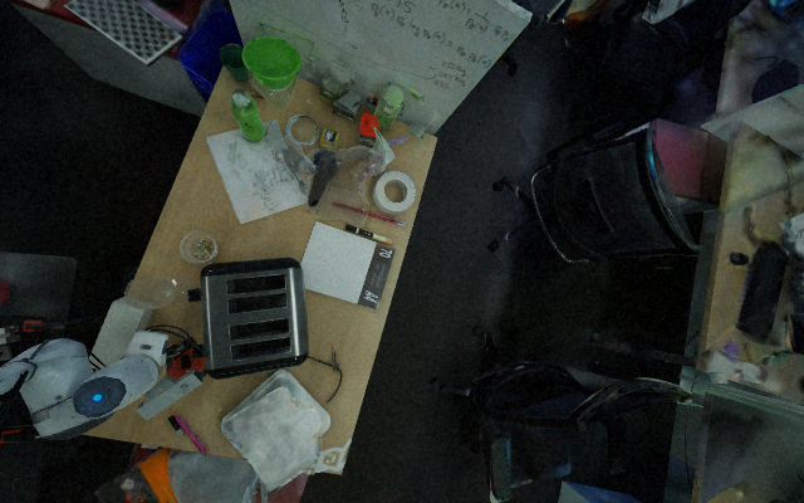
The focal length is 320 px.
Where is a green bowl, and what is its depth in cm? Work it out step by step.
Pixel: (260, 57)
Opposite edges: (252, 40), (292, 81)
Size in the image = sqrt((292 - 252)^2 + (81 - 40)^2) = 57 px
Real size: about 15.2 cm
Distance = focal length * real size / size in the image = 320 * 15.2 / 57 = 85.3 cm
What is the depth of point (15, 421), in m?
0.783
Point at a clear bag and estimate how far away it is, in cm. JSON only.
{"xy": [284, 156], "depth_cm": 102.6}
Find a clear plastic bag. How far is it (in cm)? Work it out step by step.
Pixel: (318, 186)
Opposite edges: (327, 219), (343, 148)
Size in the image = sqrt((343 - 327)^2 + (219 - 148)^2) = 73 px
Real size: about 24.0 cm
Distance = focal length * real size / size in the image = 320 * 24.0 / 73 = 105.2 cm
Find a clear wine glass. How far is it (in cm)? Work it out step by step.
Pixel: (148, 294)
Opposite edges: (160, 275), (160, 308)
Size in the image = 308 - 275 = 33 px
Real size: about 7.5 cm
Distance = focal length * real size / size in the image = 320 * 7.5 / 33 = 72.7 cm
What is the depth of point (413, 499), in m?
1.782
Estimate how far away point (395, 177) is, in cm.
107.3
